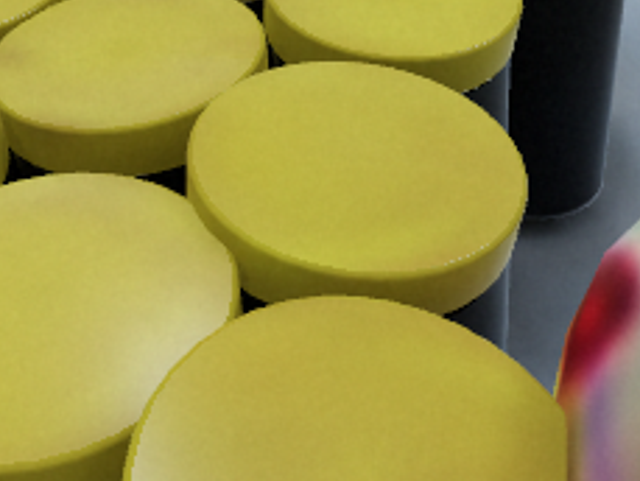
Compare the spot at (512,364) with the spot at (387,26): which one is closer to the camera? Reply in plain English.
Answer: Between the spot at (512,364) and the spot at (387,26), the one more in the foreground is the spot at (512,364).
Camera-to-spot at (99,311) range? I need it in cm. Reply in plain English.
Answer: From the lens, the spot at (99,311) is about 7.1 cm away.
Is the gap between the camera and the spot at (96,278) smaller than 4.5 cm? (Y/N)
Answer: N
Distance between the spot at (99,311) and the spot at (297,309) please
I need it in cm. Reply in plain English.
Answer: The vector from the spot at (99,311) to the spot at (297,309) has a length of 1.6 cm.
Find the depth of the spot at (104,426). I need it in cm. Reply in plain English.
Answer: From the lens, the spot at (104,426) is about 6.3 cm away.
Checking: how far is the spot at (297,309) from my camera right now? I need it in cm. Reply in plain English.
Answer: From where the picture was taken, the spot at (297,309) is about 6.9 cm away.
